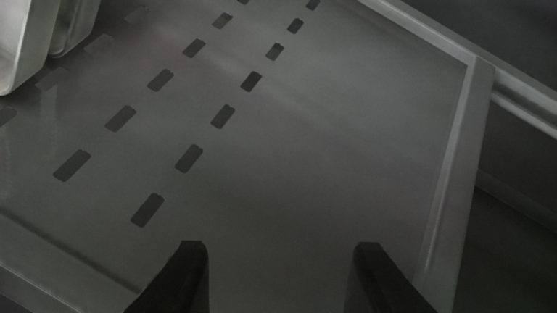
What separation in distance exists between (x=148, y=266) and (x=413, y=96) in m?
0.241

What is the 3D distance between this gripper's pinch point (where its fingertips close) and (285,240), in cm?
17.1

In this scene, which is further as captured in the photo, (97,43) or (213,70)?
(97,43)

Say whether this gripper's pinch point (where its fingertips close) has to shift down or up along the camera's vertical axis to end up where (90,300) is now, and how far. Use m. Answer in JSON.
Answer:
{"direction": "down", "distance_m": 0.028}

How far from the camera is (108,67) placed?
1.079 feet

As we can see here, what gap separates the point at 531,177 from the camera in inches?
38.18

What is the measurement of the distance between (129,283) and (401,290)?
0.172m

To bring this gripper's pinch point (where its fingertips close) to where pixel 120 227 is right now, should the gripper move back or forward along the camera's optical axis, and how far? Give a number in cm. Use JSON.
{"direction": "forward", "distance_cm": 14.0}

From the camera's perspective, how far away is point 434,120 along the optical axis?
41.5 cm

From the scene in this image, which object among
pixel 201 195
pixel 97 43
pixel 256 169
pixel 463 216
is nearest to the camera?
pixel 201 195

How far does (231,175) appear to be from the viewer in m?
0.310

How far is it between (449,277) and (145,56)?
0.201 meters

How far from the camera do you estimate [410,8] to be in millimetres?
491

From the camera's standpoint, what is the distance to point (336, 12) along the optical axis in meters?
0.463

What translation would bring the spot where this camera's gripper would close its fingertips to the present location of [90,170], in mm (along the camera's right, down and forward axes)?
(-85, -19, 154)

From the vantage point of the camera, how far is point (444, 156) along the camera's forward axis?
0.392 meters

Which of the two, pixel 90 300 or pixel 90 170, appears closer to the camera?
pixel 90 300

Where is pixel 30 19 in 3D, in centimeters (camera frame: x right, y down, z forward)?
(-10.4, -5.8, 25.8)

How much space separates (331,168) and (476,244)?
59.1cm

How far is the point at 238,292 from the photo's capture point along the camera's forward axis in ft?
0.872

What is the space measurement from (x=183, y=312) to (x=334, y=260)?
211 millimetres

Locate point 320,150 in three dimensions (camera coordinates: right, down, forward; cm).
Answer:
(2.4, -0.4, 35.0)

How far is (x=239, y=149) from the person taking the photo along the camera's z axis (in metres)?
0.325

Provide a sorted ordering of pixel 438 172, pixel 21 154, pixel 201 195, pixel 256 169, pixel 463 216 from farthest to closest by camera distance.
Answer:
pixel 438 172, pixel 463 216, pixel 256 169, pixel 201 195, pixel 21 154

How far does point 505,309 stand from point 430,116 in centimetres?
48.5

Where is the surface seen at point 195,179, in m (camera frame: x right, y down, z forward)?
(-0.040, 0.011, 0.300)

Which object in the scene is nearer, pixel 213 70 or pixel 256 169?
pixel 256 169
